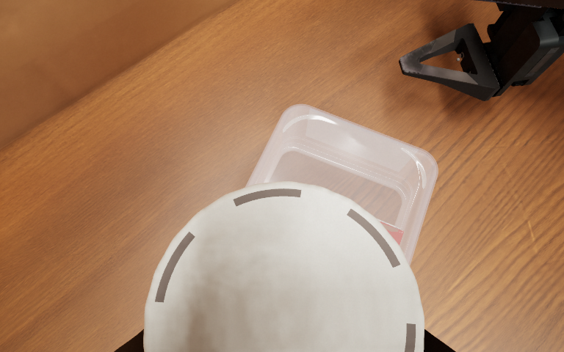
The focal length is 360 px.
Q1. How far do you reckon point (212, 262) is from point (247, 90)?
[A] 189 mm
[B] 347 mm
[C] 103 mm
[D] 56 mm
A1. [B] 347 mm

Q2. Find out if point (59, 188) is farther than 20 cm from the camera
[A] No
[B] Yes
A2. [B] Yes

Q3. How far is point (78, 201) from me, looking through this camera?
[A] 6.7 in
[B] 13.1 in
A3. [B] 13.1 in

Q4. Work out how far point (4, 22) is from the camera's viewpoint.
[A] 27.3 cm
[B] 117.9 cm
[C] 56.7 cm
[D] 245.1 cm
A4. [A] 27.3 cm

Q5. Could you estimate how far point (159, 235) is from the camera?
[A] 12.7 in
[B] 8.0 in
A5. [A] 12.7 in

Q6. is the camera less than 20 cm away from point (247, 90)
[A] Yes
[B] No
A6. [B] No

